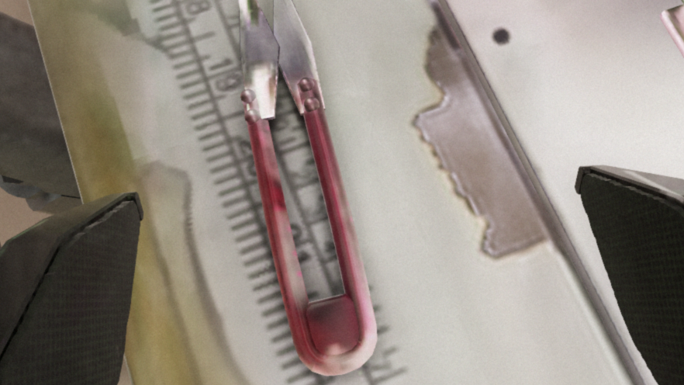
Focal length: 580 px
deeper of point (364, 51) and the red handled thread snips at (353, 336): Point (364, 51)
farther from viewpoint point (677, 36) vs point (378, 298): Point (677, 36)
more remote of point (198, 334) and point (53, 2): Point (53, 2)
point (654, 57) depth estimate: 15.9cm
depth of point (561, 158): 14.9cm
